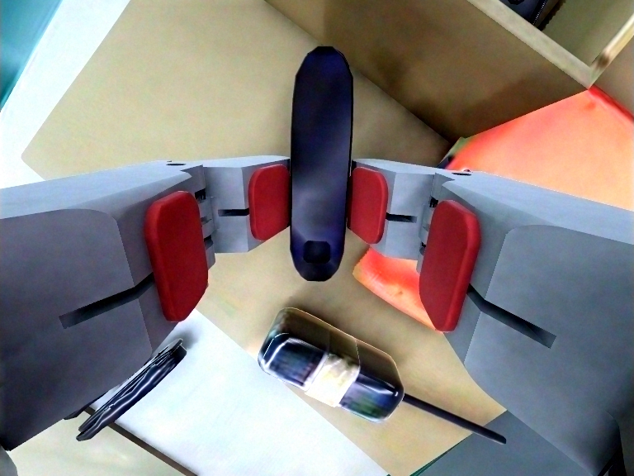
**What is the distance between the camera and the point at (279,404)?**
207 mm

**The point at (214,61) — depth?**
154 mm

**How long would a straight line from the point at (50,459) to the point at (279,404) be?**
197 mm

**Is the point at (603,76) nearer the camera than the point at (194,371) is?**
yes

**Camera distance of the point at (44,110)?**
165 mm

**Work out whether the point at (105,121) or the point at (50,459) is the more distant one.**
the point at (50,459)

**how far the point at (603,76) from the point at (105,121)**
296 mm

